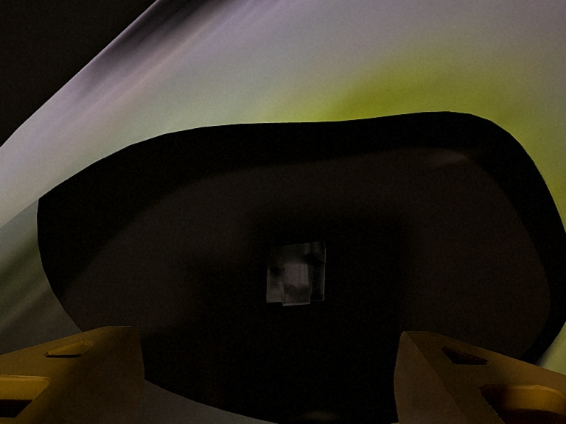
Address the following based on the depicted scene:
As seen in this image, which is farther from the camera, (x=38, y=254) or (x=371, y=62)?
(x=38, y=254)

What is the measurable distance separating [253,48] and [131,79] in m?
0.02

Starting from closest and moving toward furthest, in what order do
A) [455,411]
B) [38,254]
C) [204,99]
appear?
[455,411]
[204,99]
[38,254]

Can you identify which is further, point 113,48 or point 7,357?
point 113,48

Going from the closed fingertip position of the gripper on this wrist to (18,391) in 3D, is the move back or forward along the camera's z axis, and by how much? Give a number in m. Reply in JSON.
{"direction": "back", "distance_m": 0.023}

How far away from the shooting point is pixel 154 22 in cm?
10.0

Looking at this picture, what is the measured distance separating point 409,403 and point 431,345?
1.2 centimetres

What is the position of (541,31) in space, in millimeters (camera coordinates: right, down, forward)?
(48, -33, 98)

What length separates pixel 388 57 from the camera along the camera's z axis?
3.84 inches

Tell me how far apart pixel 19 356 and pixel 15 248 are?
0.227 feet

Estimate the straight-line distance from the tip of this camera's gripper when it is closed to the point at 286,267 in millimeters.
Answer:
44

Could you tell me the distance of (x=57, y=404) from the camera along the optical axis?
0.06 m

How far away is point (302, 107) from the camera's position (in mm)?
98

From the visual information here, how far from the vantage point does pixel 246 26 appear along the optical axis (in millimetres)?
95

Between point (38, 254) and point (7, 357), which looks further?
point (38, 254)

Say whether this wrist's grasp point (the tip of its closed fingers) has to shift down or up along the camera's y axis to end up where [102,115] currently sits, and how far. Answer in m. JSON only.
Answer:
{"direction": "up", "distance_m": 0.043}

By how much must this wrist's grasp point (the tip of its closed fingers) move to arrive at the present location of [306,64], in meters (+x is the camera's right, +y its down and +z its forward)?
(0.007, -0.052, 0.001)

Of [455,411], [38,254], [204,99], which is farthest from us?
[38,254]

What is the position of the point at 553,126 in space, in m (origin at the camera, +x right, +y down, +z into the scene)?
(0.054, -0.017, 0.106)

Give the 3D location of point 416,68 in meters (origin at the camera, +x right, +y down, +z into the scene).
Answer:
(0.025, -0.026, 0.099)

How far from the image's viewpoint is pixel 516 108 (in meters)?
0.10

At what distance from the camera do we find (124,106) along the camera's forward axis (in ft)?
0.31

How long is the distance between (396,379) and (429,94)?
0.05 metres

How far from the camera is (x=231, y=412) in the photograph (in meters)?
0.17

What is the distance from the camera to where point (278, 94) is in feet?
0.32

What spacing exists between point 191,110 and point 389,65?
37 millimetres

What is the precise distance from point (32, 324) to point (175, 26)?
0.10 metres
